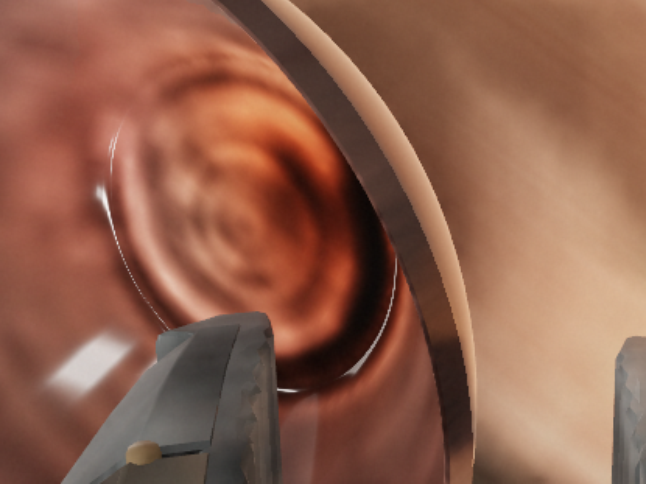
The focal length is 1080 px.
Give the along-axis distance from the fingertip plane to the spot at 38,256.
roughly 72 millimetres
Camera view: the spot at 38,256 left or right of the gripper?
left
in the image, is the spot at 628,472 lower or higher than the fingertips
lower
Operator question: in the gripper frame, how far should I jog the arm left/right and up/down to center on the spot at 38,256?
left by 88 millimetres / down by 11 millimetres
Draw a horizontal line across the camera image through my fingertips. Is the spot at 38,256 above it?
yes
